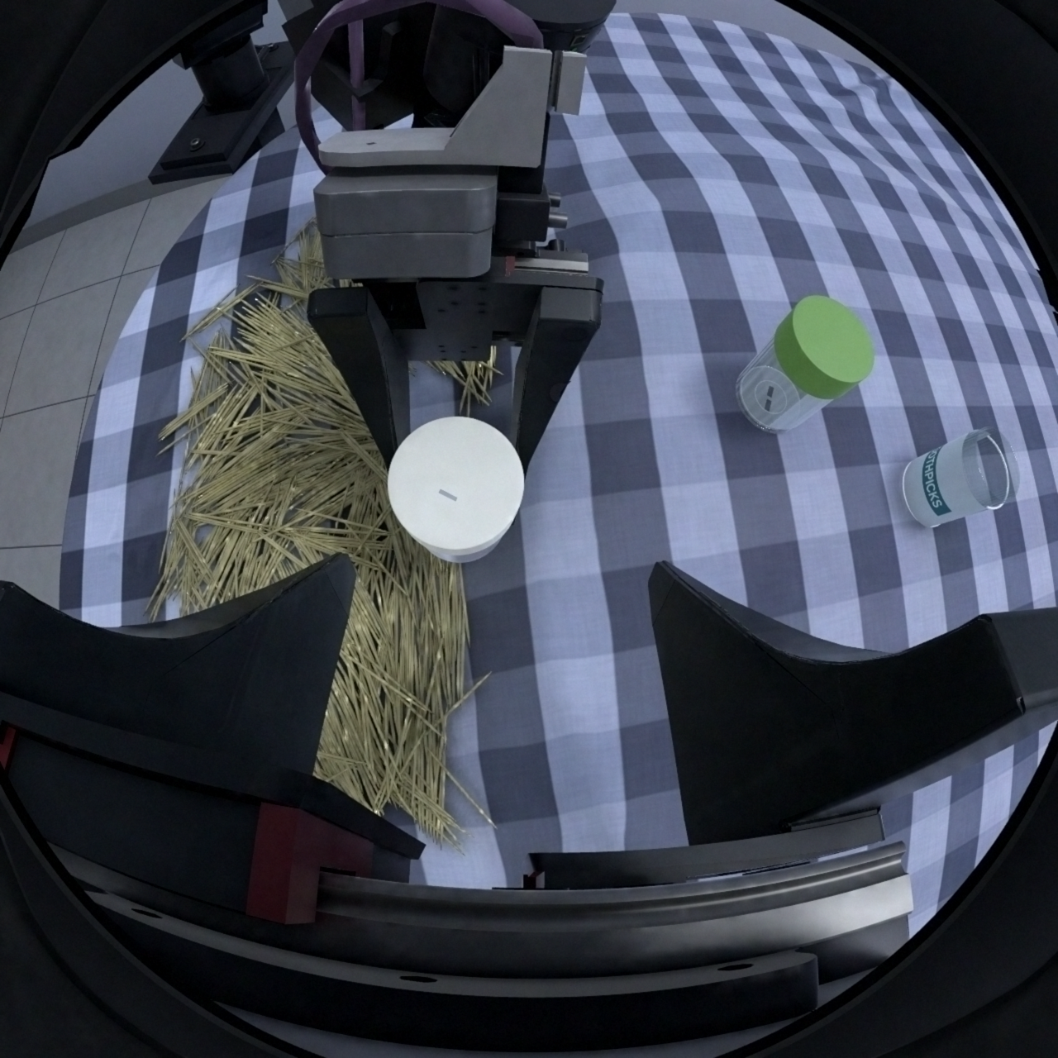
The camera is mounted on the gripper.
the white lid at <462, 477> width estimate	5 cm.
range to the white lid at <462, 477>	20 cm.
